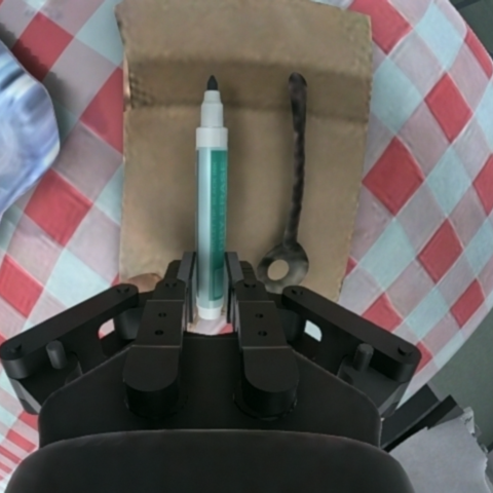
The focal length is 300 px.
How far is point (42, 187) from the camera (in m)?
0.175
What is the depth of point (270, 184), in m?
0.168
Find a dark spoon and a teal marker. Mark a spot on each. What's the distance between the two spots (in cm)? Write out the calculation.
Dark spoon: pixel (295, 262), depth ≈ 18.1 cm
Teal marker: pixel (207, 276), depth ≈ 15.2 cm
Difference across the image ≈ 5.5 cm
Depth difference = 18.1 - 15.2 = 2.9 cm
Total distance = √(difference across the image² + depth difference²) = √(5.5² + 2.9²) = 6.2 cm
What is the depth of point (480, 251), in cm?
18.6
